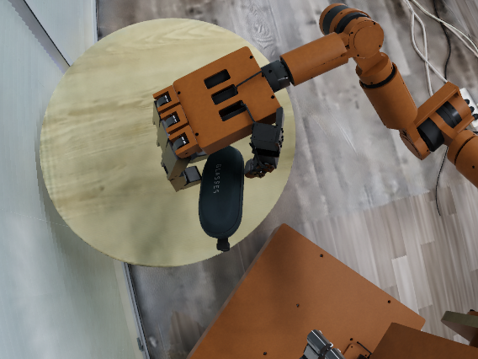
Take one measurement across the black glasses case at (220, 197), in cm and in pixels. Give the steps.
True size ≈ 6.9 cm
Endpoints: (199, 197), (243, 199)
Apparent size = √((243 − 199)² + (199 − 197)²) = 44 px
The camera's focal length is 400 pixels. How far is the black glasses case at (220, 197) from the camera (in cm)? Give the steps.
Distance = focal length × true size ÷ apparent size = 400 × 6.9 ÷ 44 = 62.7 cm
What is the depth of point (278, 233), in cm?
127.6
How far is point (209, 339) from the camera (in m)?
1.199
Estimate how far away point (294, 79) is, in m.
0.545
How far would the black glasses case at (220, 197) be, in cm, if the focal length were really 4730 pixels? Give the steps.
Distance = focal length × true size ÷ apparent size = 4730 × 6.9 ÷ 44 = 741.8 cm
